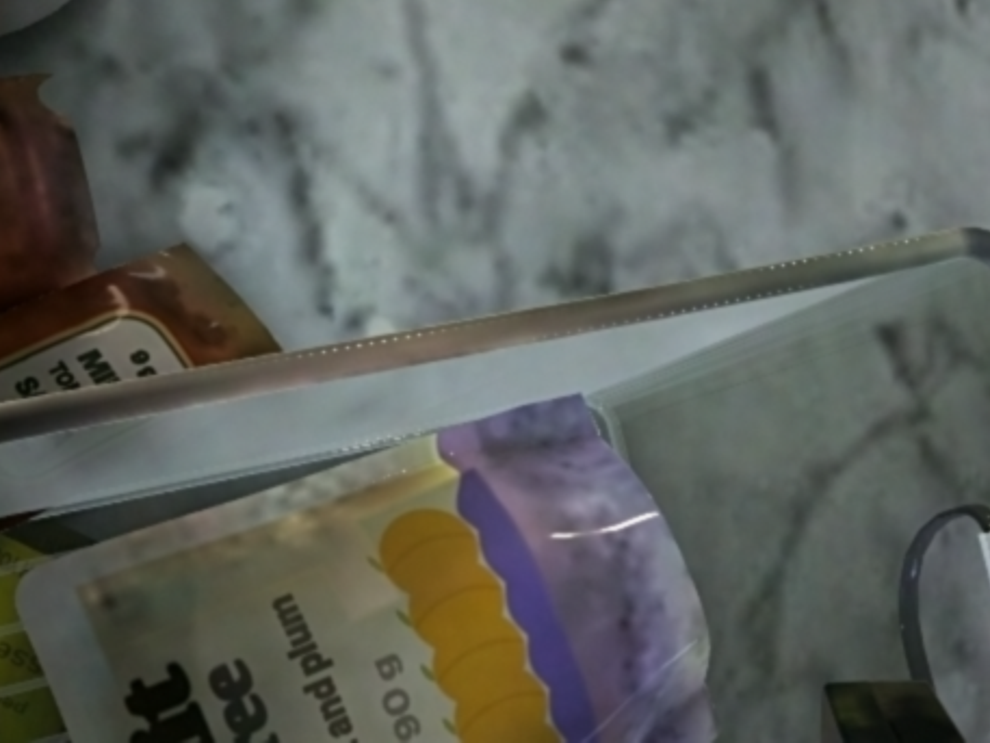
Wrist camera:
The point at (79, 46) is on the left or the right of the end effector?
Left

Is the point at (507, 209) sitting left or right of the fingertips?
Left

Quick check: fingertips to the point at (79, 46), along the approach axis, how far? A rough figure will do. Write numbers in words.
Twelve centimetres

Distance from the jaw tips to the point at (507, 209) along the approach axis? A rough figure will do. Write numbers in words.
Fourteen centimetres

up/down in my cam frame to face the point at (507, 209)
Up

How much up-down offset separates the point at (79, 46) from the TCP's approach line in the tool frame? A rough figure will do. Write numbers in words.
Up: eight centimetres

